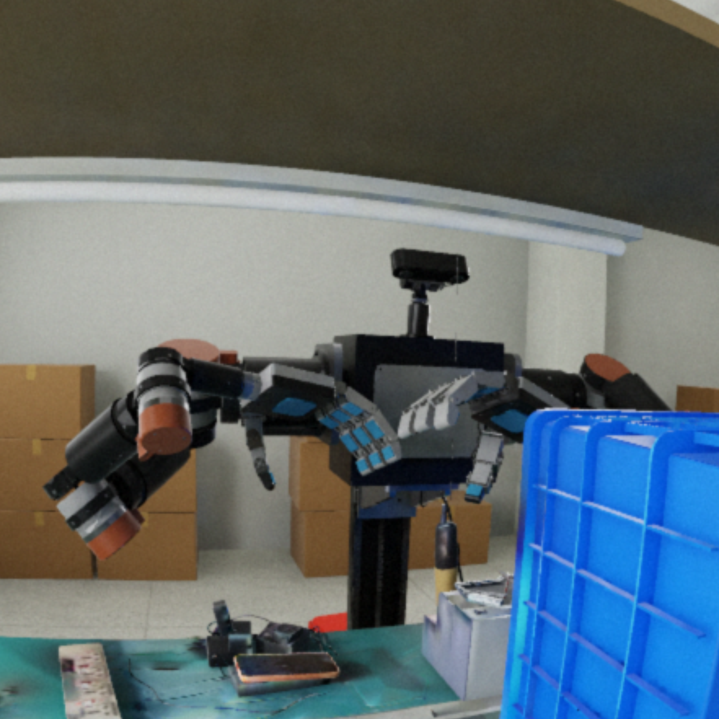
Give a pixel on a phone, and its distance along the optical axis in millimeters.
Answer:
[268, 664], 896 millimeters

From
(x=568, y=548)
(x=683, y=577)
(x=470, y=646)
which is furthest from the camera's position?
(x=470, y=646)

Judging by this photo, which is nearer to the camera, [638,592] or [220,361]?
[638,592]

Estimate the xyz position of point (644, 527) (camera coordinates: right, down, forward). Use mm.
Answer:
(253, 146, 497)

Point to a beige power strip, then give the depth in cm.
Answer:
(88, 713), 70.3 cm

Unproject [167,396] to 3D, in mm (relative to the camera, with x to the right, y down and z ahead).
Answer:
(-245, 45, 764)

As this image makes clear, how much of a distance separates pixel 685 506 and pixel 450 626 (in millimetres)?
551

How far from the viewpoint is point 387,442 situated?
99.6 centimetres

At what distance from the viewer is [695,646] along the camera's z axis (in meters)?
0.437

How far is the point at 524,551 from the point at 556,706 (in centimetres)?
19.4

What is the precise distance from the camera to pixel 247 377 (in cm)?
89.5

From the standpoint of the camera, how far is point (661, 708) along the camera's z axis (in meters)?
0.462

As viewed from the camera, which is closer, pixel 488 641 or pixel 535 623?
pixel 535 623

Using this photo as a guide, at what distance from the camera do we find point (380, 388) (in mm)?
1134

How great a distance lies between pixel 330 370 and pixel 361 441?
0.174 m

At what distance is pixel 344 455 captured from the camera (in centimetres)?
117.1

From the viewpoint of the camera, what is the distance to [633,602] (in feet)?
1.639

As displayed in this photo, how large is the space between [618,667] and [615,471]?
196 mm

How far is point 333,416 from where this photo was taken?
1020 millimetres
